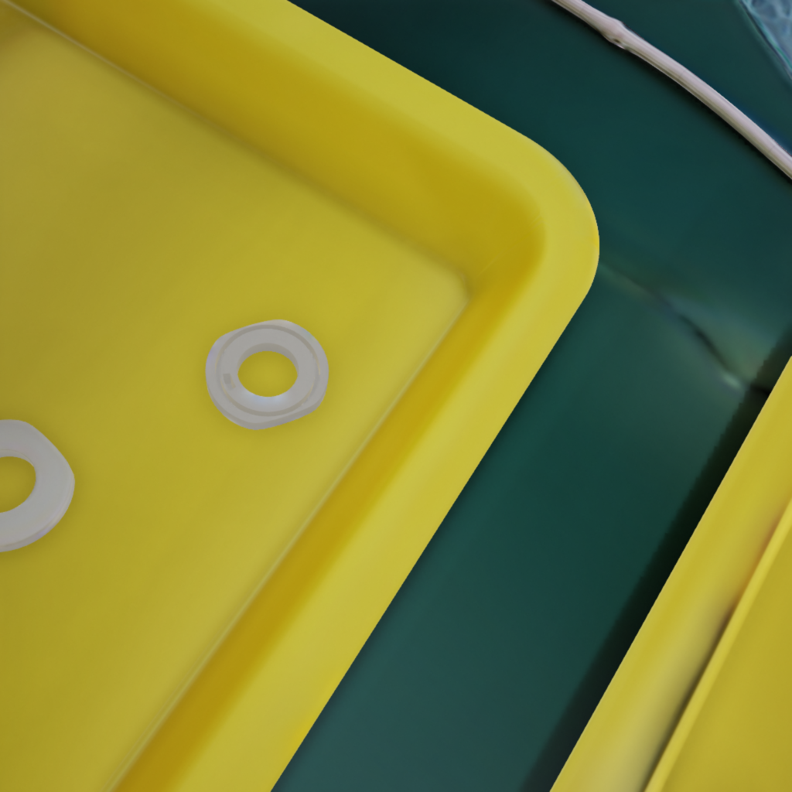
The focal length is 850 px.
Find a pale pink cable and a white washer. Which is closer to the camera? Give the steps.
Pale pink cable: at (679, 72), depth ≈ 25.4 cm
White washer: at (48, 500), depth ≈ 16.8 cm
Comparison: 16.8 < 25.4
Closer: white washer
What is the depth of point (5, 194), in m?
0.204
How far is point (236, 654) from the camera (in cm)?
15.0
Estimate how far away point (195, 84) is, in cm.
21.9
